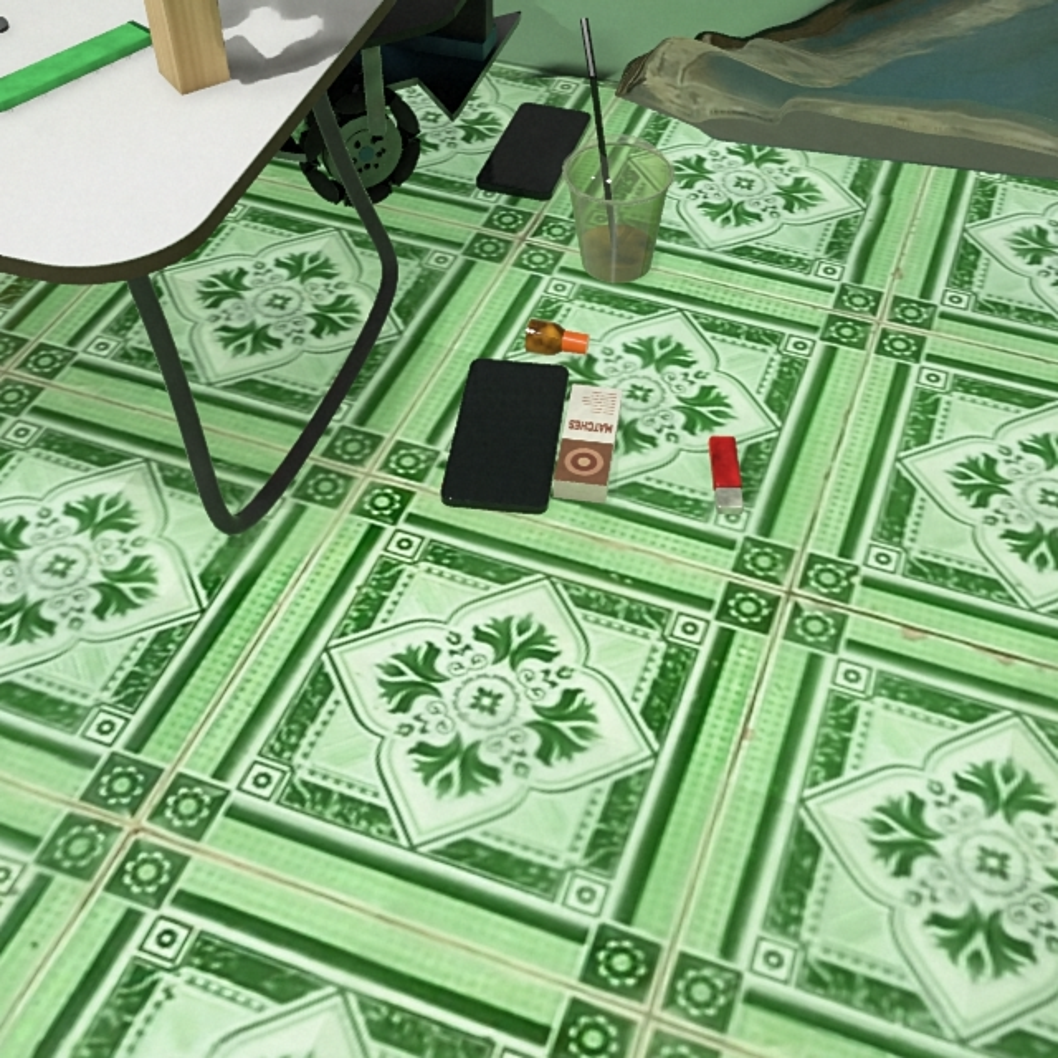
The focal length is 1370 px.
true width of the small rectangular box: 5 centimetres
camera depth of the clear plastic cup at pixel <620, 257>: 154 centimetres
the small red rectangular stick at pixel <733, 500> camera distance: 133 centimetres
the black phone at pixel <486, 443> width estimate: 11 centimetres
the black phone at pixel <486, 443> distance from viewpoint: 138 centimetres
